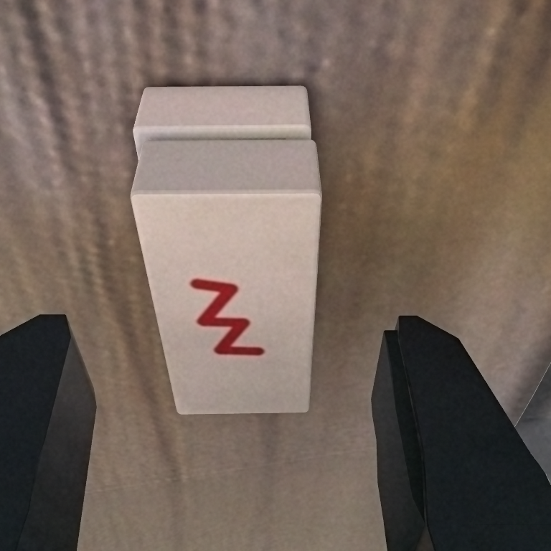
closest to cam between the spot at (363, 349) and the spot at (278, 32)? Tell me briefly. The spot at (278, 32), I think.
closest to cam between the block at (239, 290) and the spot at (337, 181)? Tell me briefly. The block at (239, 290), I think.
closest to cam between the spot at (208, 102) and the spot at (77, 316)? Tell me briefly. The spot at (208, 102), I think.
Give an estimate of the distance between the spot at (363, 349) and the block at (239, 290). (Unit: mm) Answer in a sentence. My estimate is 70 millimeters.
